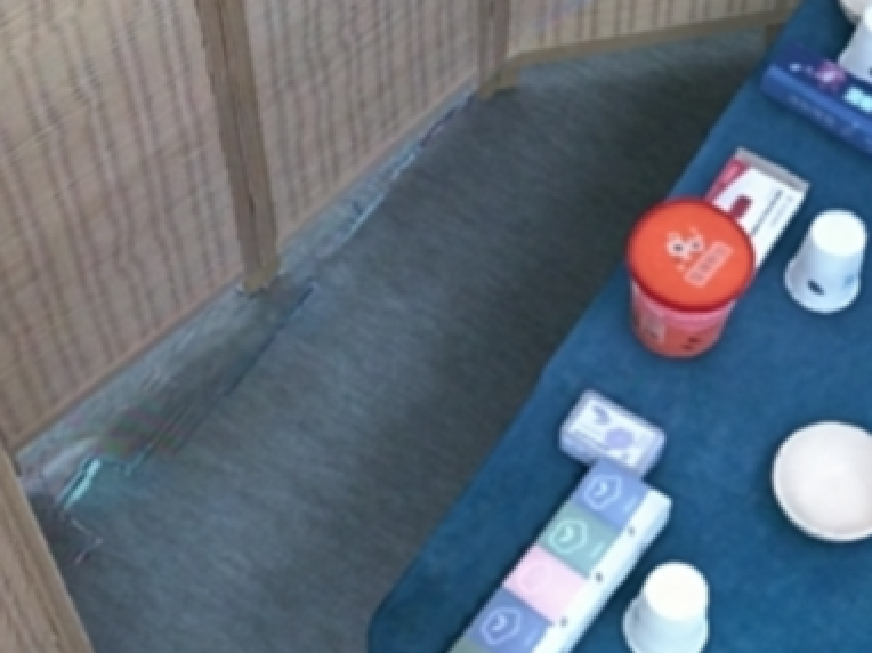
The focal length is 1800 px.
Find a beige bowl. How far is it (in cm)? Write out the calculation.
Location: (820, 471)
Edges: (838, 422), (838, 540)
Size in the image = 540 - 422 = 118 px
True size ≈ 11.1 cm
Depth = focal length * true size / size in the image = 1800 * 11.1 / 118 = 169.3 cm
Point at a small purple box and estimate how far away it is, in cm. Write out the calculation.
Location: (644, 441)
Edges: (568, 415), (654, 465)
Size in the image = sqrt((654 - 568)^2 + (465 - 415)^2) = 99 px
True size ≈ 9.4 cm
Depth = focal length * true size / size in the image = 1800 * 9.4 / 99 = 170.9 cm
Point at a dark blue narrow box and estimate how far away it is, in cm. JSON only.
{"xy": [861, 129], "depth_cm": 187.3}
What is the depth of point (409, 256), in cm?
272.8
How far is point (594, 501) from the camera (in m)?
1.65
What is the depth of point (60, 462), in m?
2.55
